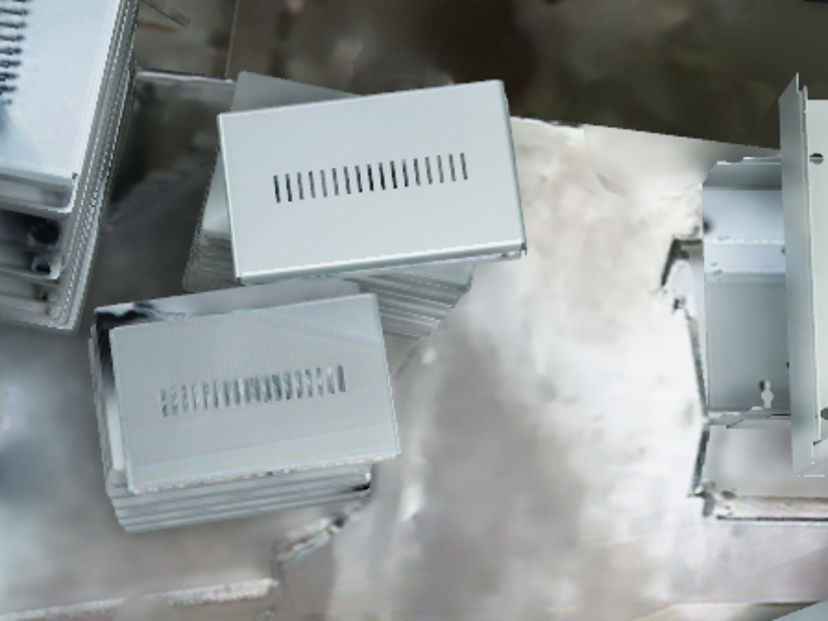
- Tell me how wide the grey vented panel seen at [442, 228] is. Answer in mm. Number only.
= 106
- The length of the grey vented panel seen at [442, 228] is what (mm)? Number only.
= 174
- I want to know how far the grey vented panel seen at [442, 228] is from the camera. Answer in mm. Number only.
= 979
